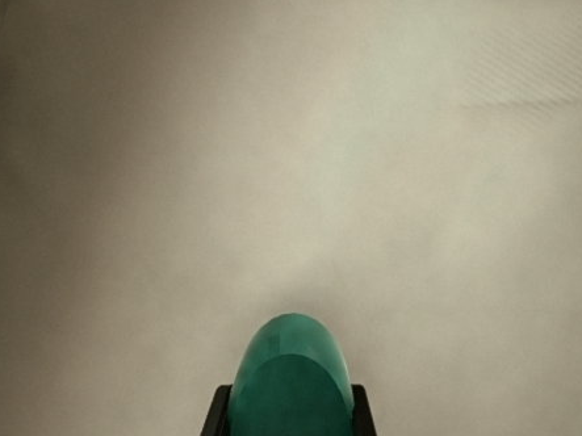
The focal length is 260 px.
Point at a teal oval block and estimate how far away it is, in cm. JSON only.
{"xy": [267, 413], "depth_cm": 7.7}
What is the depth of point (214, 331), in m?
0.128
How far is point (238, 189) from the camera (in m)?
0.122
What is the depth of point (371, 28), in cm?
11.7
